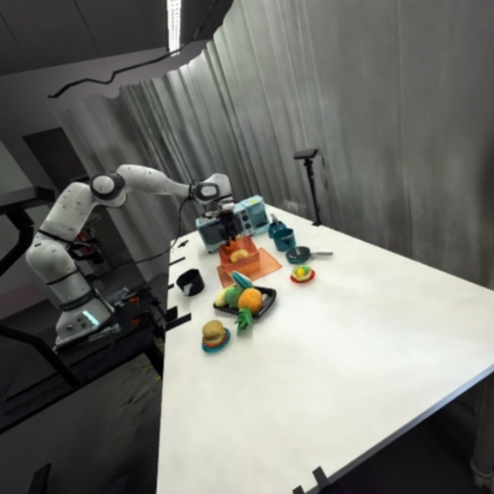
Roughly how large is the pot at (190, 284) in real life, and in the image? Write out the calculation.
True size ≈ 10.8 cm
Edges: (180, 288), (202, 277)
Size in pixels = √((202 - 180)² + (288 - 277)²) = 25 px
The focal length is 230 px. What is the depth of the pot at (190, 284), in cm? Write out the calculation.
Depth = focal length × true size / size in pixels = 230 × 10.8 / 25 = 99.4 cm
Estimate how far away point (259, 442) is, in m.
0.463
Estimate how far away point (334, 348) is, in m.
0.595
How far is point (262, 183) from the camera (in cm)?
254.4
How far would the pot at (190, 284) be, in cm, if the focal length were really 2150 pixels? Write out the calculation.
Depth = focal length × true size / size in pixels = 2150 × 10.8 / 25 = 928.8 cm
